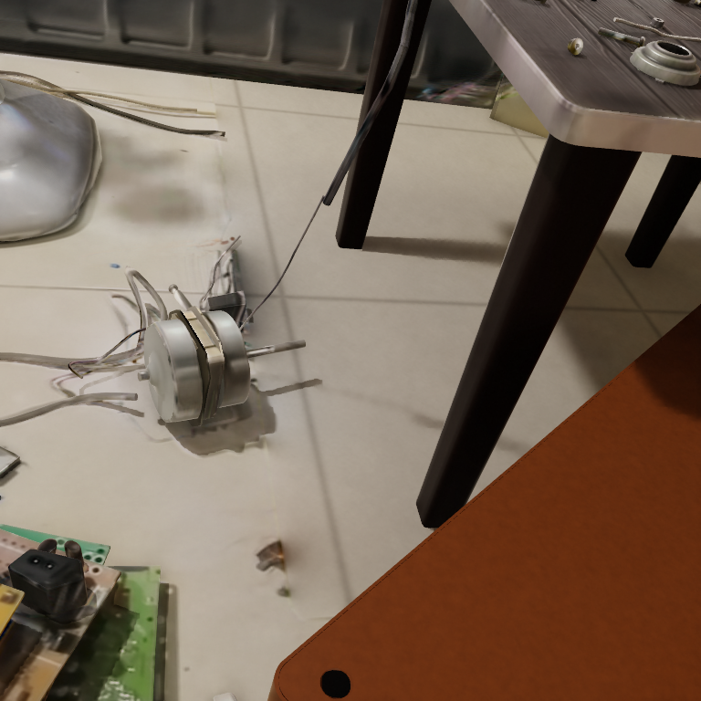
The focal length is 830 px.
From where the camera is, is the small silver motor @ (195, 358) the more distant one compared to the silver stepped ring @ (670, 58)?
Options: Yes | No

Yes

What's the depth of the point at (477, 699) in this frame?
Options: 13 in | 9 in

13 in

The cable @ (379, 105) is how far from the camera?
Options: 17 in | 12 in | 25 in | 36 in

25 in

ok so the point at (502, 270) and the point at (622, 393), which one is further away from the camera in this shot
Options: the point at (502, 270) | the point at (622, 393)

the point at (502, 270)

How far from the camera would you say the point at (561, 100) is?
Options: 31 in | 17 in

17 in

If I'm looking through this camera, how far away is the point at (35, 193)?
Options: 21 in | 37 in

37 in

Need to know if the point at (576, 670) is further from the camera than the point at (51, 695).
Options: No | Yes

No

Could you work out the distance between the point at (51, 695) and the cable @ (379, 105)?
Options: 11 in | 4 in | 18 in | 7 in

18 in

